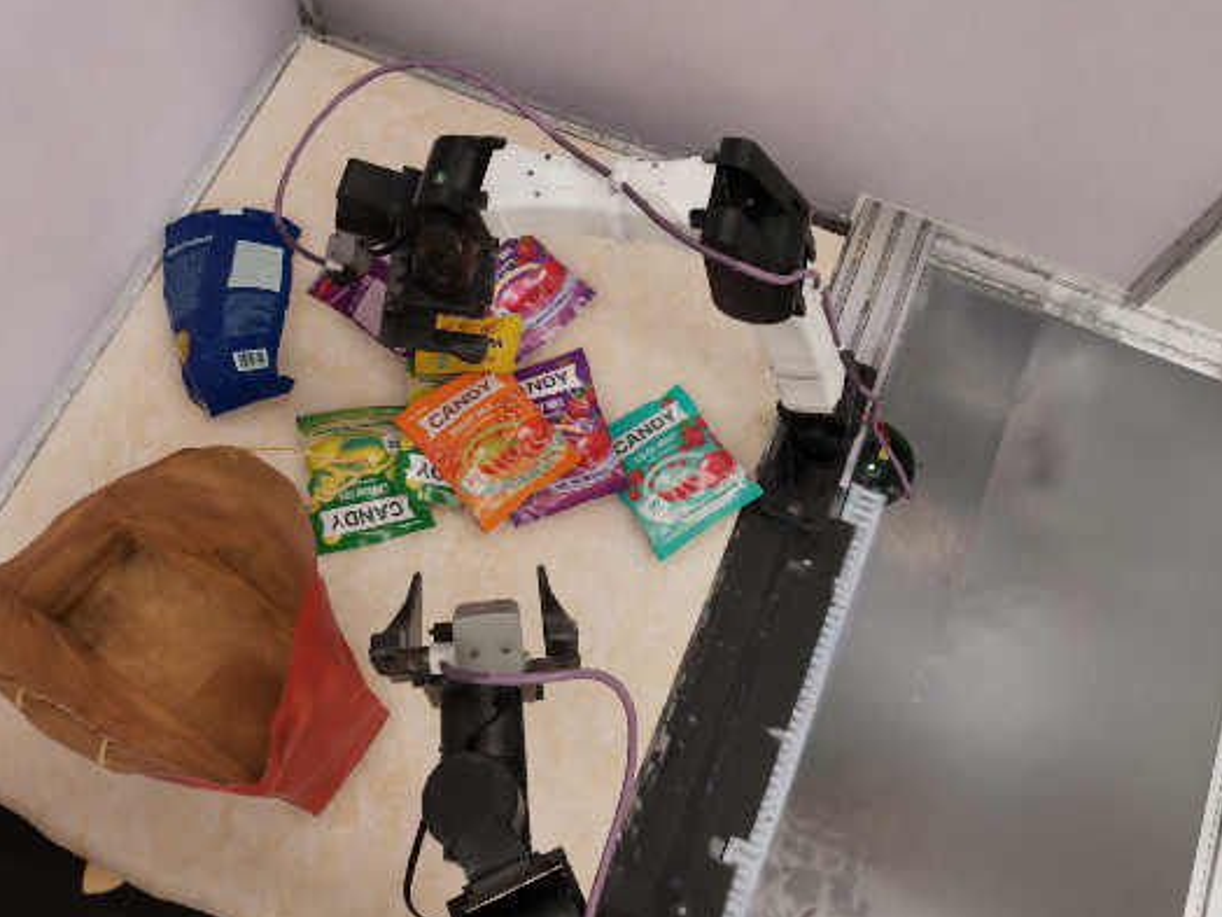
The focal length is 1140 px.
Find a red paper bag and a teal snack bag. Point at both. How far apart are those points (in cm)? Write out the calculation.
Red paper bag: at (218, 680), depth: about 111.6 cm
Teal snack bag: at (700, 474), depth: about 117.6 cm
Offset in the image plane: about 52.0 cm
Depth offset = 117.6 - 111.6 = 6.0 cm
Straight-line distance = sqrt(offset in the image plane^2 + depth offset^2) = sqrt(52.0^2 + 6.0^2) = 52.3 cm
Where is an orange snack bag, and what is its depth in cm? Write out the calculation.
Pixel: (490, 418)
Opposite edges: (444, 385), (531, 493)
Apparent size = sqrt((531 - 444)^2 + (493 - 385)^2) = 139 px
Actual size: about 15.0 cm
Distance = focal length * actual size / apparent size = 1140 * 15.0 / 139 = 123.0 cm
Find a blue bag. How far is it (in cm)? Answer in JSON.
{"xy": [220, 316], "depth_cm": 120.0}
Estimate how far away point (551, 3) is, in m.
1.28
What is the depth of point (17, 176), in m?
1.09
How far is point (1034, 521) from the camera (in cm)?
118.4
